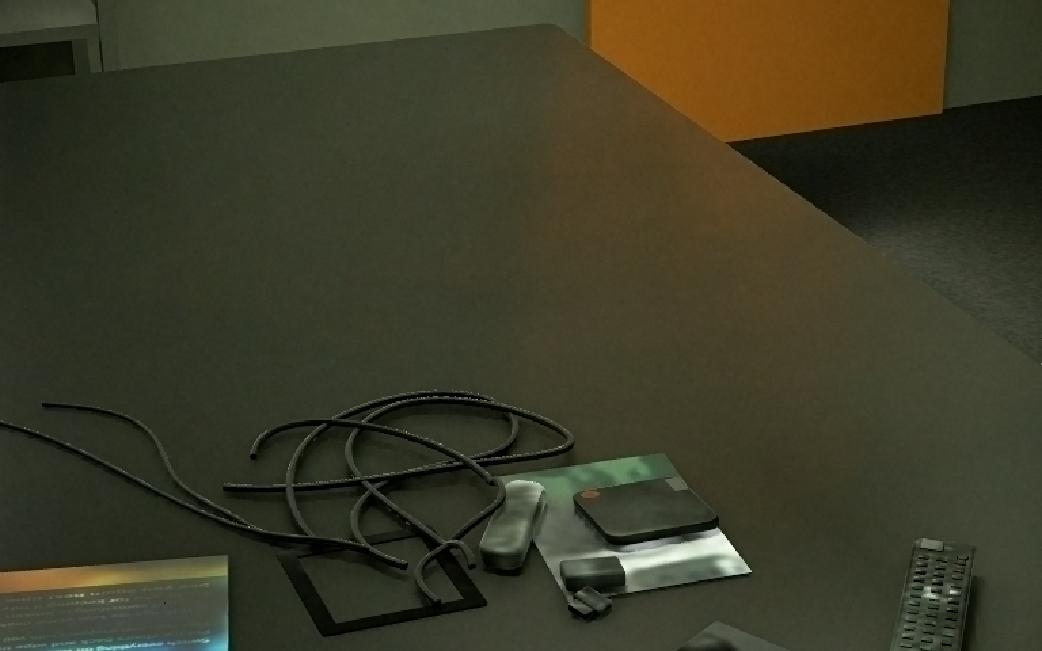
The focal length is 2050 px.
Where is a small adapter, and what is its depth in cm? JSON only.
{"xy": [596, 578], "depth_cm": 142.3}
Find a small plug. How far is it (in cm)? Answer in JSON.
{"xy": [578, 606], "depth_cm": 139.9}
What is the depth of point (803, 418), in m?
1.679
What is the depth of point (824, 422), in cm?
167.2
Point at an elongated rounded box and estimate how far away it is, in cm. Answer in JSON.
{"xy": [525, 507], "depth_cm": 151.1}
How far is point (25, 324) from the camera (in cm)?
189.1
